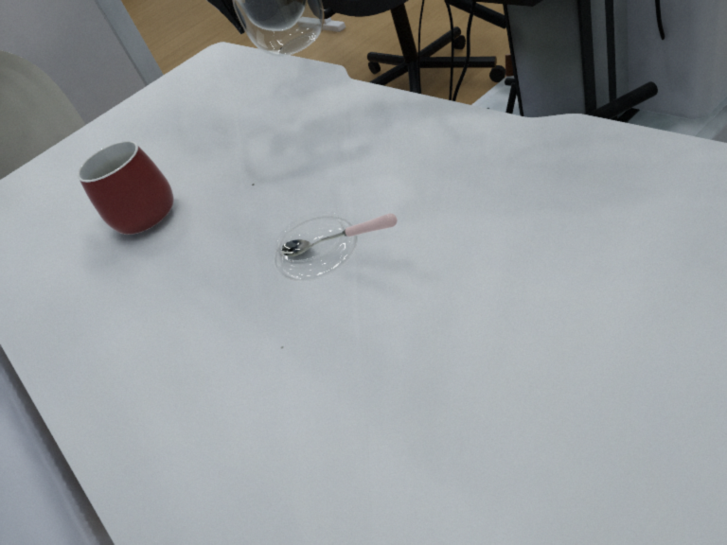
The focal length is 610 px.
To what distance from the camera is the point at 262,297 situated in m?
0.61

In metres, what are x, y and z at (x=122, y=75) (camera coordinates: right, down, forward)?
(-0.803, -0.657, 2.028)

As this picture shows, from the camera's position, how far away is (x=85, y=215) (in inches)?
33.72

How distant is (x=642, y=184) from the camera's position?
1.828 feet

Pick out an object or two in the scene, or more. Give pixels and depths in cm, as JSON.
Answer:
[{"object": "red cup", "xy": [119, 191], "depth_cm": 72.2}, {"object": "spoon", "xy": [291, 246], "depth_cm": 64.6}]

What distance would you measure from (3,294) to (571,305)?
0.69 metres

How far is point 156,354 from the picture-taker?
1.970 feet

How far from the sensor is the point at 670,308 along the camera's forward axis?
1.496 feet

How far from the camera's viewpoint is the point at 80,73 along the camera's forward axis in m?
1.94

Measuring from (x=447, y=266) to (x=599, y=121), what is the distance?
24.5cm

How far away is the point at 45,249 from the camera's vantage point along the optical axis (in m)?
0.82

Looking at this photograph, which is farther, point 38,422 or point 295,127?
point 295,127

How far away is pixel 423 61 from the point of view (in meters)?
2.26

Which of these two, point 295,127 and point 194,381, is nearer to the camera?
point 194,381

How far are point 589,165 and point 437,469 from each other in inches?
13.60

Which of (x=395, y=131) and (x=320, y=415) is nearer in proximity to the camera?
(x=320, y=415)

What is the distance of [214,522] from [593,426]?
279 millimetres

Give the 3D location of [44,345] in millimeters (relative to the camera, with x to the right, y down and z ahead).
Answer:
(-351, 81, 668)
